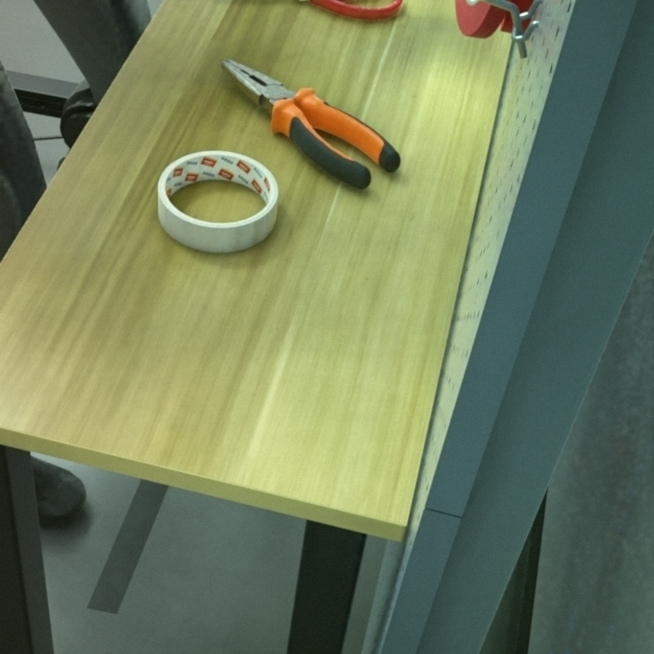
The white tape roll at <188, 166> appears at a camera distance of 844 mm.
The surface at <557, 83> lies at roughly 398 mm from the camera.
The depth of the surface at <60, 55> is 2064 mm.
